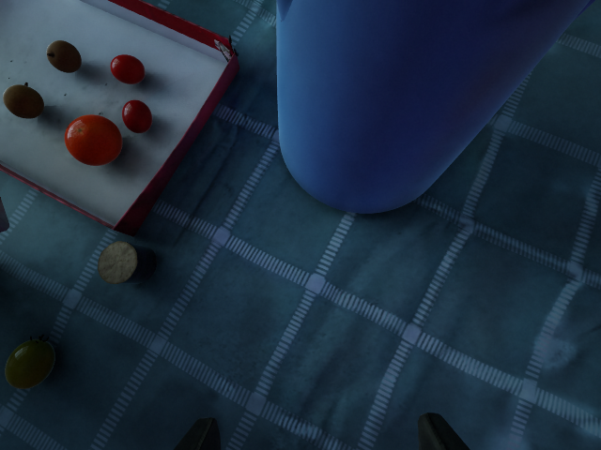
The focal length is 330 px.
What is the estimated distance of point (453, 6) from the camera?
0.10 meters

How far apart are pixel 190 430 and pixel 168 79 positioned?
1.034ft

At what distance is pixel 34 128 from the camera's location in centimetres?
30.8

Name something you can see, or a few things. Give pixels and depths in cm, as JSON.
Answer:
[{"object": "yellow-green tomato", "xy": [29, 356], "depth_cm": 24.5}, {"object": "yellowish brown fruit", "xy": [20, 97], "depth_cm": 28.3}, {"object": "red cherry tomato", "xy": [143, 122], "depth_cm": 28.4}, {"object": "dark eggplant slice", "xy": [119, 259], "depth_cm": 25.0}, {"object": "small brown longan", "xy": [66, 52], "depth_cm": 29.3}, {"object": "orange tangerine", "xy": [100, 137], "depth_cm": 26.7}]

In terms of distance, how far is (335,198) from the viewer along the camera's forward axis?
0.26m

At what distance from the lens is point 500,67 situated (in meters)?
0.12

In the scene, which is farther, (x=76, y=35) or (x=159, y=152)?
(x=76, y=35)

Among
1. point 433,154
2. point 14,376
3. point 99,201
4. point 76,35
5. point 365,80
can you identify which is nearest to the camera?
point 365,80

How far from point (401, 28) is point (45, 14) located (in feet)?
1.31

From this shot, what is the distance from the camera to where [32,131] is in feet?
1.01

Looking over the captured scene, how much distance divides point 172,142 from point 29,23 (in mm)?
206

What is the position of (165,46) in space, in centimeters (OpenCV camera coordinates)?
(-13.2, -17.5, 31.9)

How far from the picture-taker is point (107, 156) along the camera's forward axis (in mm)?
276

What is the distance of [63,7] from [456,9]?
0.41 m

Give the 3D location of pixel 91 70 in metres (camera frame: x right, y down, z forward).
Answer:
(-0.204, -0.151, 0.317)

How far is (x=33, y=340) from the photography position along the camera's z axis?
0.836ft

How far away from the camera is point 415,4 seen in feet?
0.32

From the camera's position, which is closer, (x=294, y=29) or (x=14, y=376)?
(x=294, y=29)
